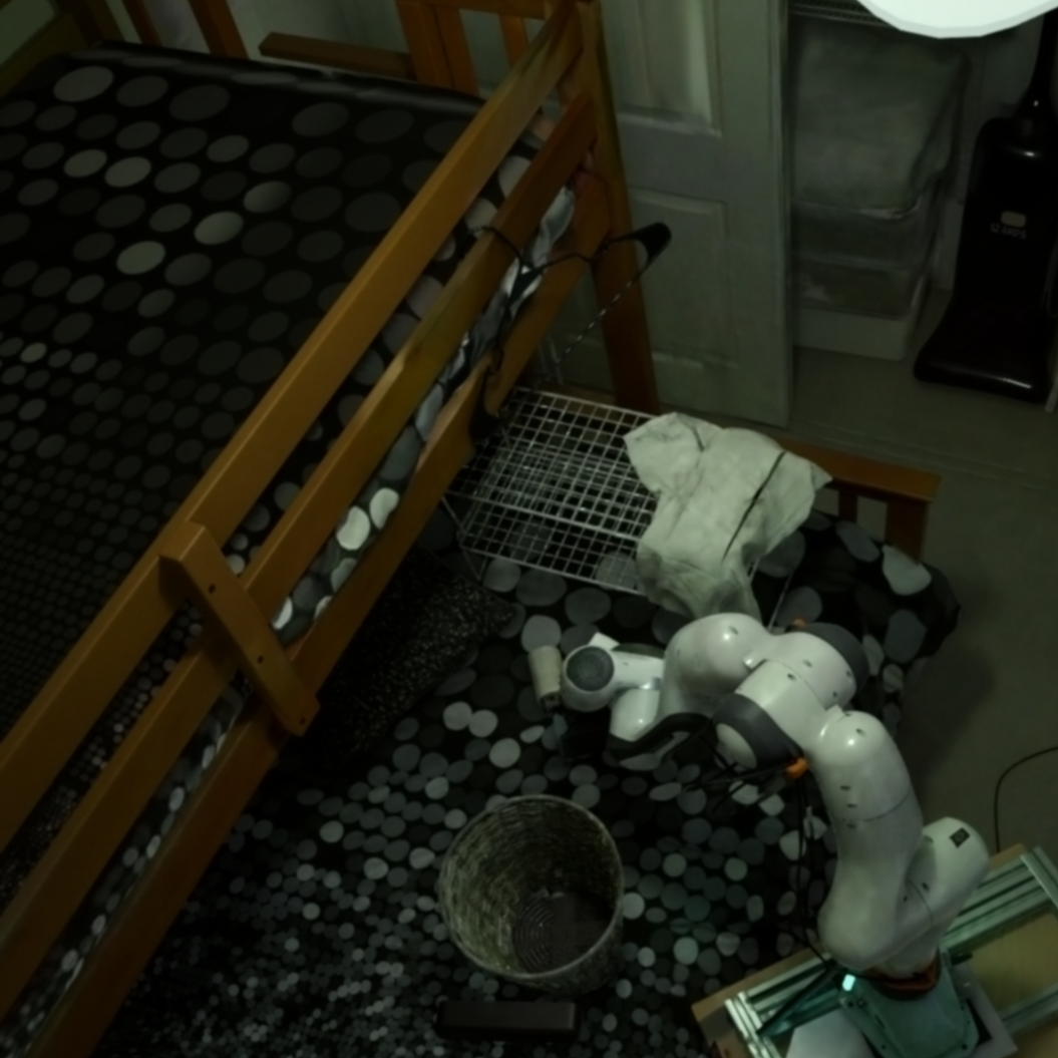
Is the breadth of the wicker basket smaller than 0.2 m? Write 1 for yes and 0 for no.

0

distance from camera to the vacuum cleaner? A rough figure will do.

approx. 3.6 m

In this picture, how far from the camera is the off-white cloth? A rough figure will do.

approx. 2.1 m

